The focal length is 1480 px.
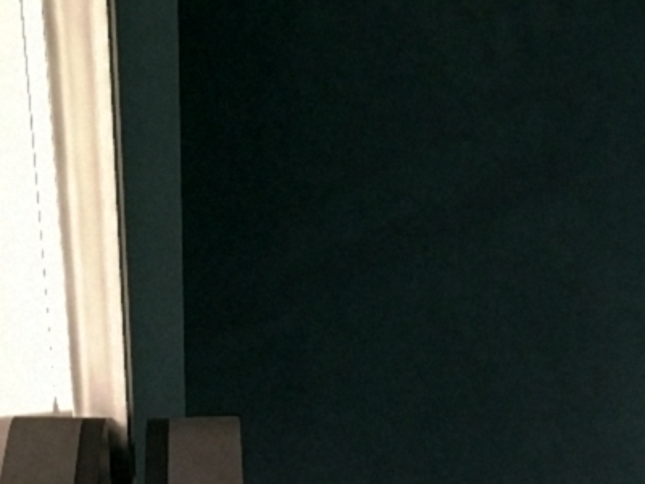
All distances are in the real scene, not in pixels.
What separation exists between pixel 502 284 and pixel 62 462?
0.087 m

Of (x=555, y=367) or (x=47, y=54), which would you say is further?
(x=555, y=367)

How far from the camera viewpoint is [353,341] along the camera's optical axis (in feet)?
0.658

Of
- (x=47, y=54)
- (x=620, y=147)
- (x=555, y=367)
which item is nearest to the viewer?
(x=47, y=54)

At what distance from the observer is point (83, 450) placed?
0.332 ft

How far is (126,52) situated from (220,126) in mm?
91

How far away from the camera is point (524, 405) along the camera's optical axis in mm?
185

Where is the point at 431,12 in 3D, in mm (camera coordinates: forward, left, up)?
(164, -12, 25)

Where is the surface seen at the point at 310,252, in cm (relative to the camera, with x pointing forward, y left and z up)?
(19.8, 0.2, -0.1)

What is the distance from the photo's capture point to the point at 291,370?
21.3 cm

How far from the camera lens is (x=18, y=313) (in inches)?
6.74

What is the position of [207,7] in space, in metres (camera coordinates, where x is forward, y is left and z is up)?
(0.188, 0.015, 0.030)

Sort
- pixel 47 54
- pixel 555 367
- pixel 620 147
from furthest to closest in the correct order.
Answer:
pixel 555 367
pixel 620 147
pixel 47 54

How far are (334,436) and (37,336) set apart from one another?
61 millimetres

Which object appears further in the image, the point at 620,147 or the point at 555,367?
the point at 555,367

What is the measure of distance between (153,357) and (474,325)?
6.6 cm

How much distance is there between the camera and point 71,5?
3.48 inches

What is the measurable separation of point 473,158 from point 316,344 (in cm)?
4.7

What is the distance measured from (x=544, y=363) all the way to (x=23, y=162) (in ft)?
0.221

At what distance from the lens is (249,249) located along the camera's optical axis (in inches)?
8.12

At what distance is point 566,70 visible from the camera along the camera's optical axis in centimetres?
15.6

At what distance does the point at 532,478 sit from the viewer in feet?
0.624
